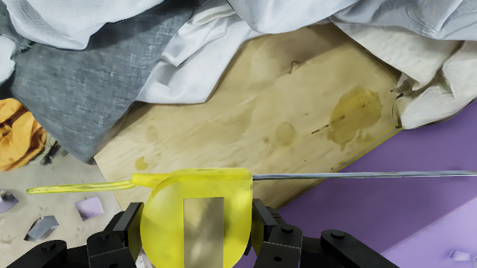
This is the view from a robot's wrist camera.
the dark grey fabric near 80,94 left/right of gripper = Left.
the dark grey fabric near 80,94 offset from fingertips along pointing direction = 15cm.
